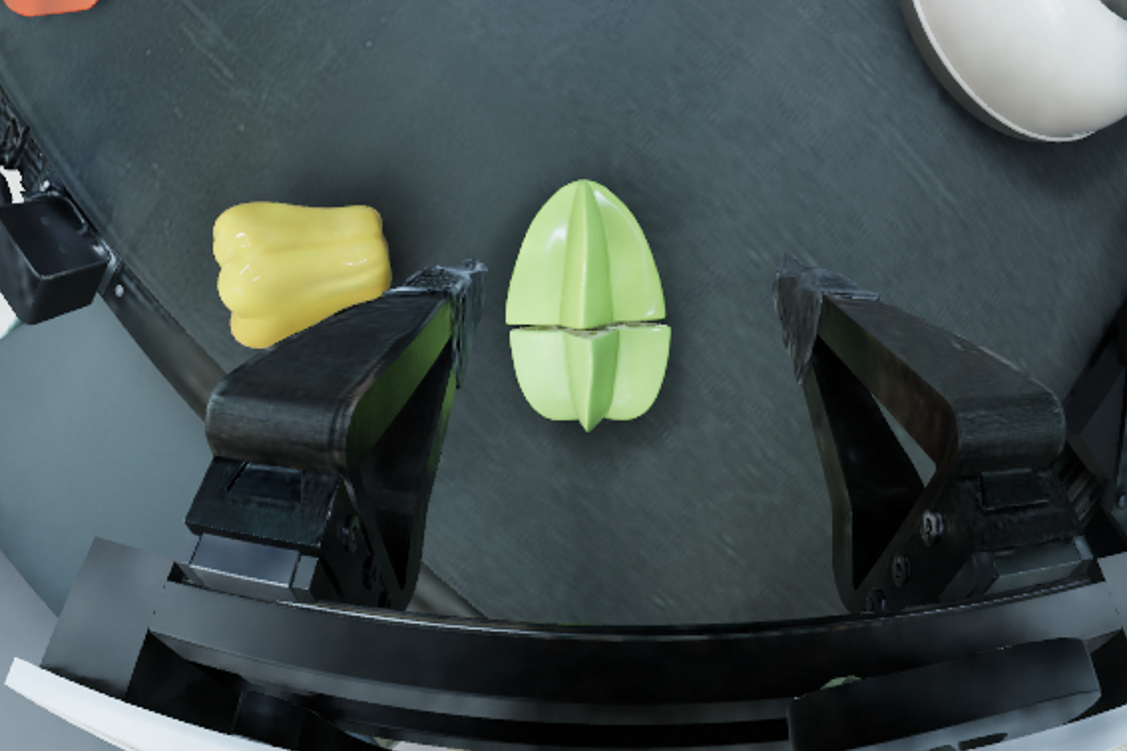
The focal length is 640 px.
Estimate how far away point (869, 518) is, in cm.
10.4
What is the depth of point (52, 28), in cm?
21.8
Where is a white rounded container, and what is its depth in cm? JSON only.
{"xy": [1070, 74], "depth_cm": 16.6}
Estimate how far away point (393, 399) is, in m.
0.089
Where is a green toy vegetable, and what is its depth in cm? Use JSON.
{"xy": [602, 251], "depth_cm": 19.3}
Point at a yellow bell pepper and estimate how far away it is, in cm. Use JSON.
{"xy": [275, 281], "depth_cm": 17.9}
